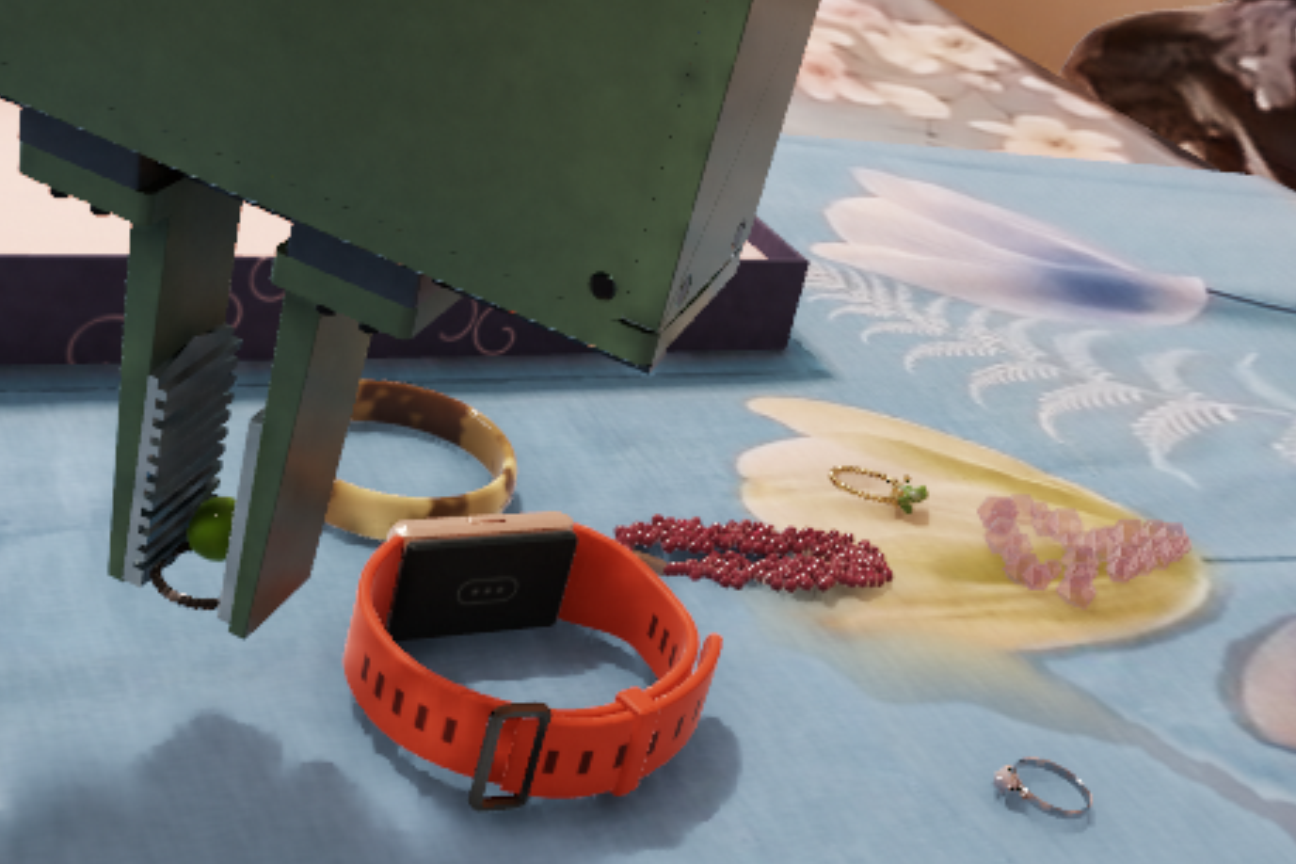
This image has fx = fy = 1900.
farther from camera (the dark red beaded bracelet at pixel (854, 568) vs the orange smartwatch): dark red beaded bracelet
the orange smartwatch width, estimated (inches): 3
